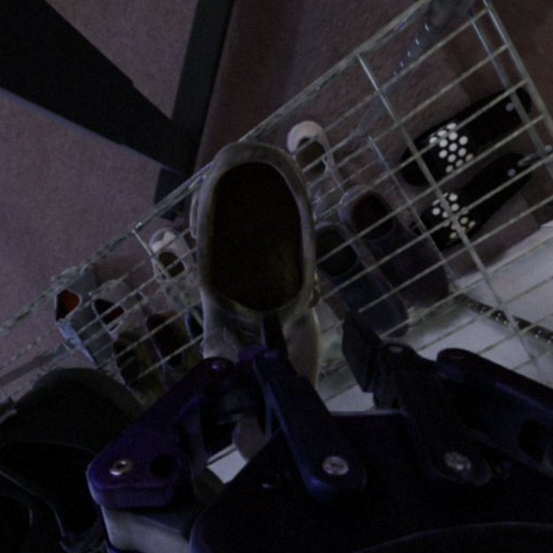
Please report the distance between the lens and point (110, 286).
Options: 56 inches | 13 inches | 113 inches | 27 inches
13 inches
How far into the scene is point (397, 103), counting from the camera?
Options: 18 inches | 9 inches | 34 inches | 5 inches
34 inches
Compute the norm of the vector from point (44, 170) to point (452, 198).
Options: 19 inches | 39 inches | 9 inches
39 inches
